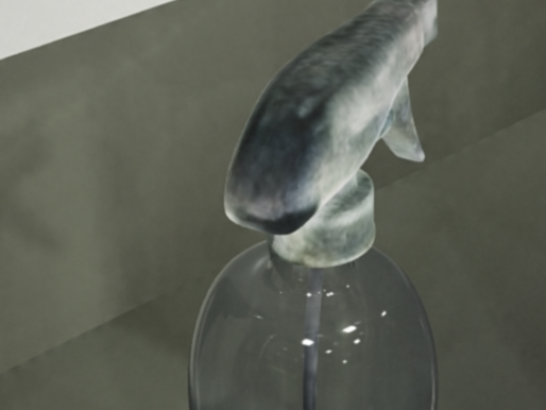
Query: In this picture, how far from the camera is the surface at (x=316, y=225)? Answer in centimeters. Round it.
Result: 38 cm
Query: Can you tell how far the surface at (x=430, y=27) is from the camera? Answer in centimeters. Round it.
Result: 40 cm
Query: distance from camera to the surface at (x=319, y=142)? Answer in centimeters. Round it.
Result: 35 cm
Query: Estimate, in the real 3D scene, the distance from the surface at (x=226, y=200) to the surface at (x=299, y=199). Answer in centimeters. Round it.
Result: 2 cm
Query: So how far away from us is the surface at (x=299, y=199) in this picture? Answer in centimeters. Round it.
Result: 35 cm
Query: What's the camera depth reading for the surface at (x=334, y=258)? Answer in centimeters. Round it.
Result: 38 cm
Query: How far away from the viewer does the surface at (x=342, y=57) sit? Answer in centimeters. Round it.
Result: 37 cm
